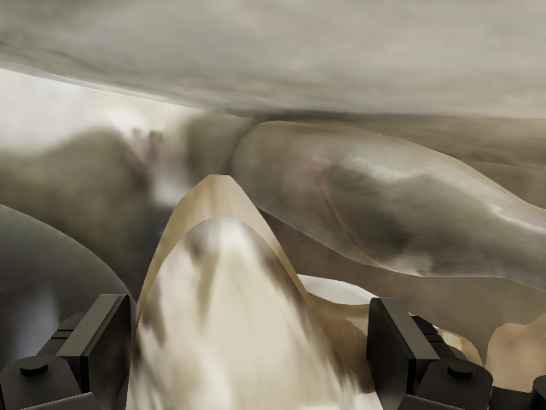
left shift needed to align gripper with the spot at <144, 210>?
Yes
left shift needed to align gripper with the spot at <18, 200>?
Yes
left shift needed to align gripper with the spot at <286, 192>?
No
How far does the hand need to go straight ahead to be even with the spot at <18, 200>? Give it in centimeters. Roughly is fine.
15 cm
